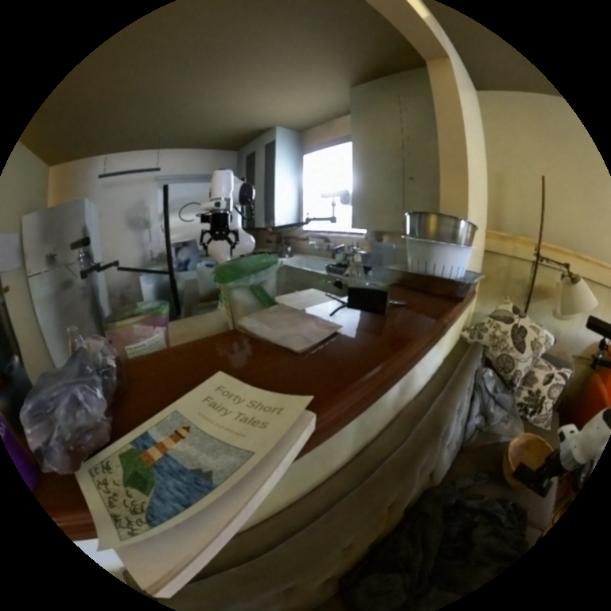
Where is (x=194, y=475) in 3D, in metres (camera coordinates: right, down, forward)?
(-0.074, 0.113, 0.110)

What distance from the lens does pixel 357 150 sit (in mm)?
1360

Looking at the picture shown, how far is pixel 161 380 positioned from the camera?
246mm

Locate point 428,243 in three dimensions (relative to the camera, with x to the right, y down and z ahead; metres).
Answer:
(0.354, -0.177, 0.576)

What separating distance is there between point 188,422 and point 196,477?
69 millimetres

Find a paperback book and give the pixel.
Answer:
(212, 431)

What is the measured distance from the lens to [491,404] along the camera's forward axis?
753mm

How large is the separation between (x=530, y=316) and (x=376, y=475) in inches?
58.24

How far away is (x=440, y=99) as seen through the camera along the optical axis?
566 mm

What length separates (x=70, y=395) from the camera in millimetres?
102

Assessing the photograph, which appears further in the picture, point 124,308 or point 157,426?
point 124,308

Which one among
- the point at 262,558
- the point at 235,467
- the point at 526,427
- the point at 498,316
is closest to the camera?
the point at 235,467

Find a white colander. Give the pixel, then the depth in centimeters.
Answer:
[449,255], 55.5 centimeters

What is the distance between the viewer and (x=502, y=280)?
1127 mm

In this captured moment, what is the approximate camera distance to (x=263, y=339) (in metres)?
0.364

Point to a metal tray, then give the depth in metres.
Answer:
(422, 282), 0.640 metres

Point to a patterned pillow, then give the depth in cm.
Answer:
(508,339), 86.2 cm

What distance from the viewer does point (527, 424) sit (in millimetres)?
660

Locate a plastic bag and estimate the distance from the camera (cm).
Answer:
(76, 414), 9.4 cm

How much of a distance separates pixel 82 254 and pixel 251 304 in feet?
2.077

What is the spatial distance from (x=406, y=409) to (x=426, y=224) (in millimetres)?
589

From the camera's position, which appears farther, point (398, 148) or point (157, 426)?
point (398, 148)

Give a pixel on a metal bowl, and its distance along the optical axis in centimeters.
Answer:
(425,230), 57.7 centimeters
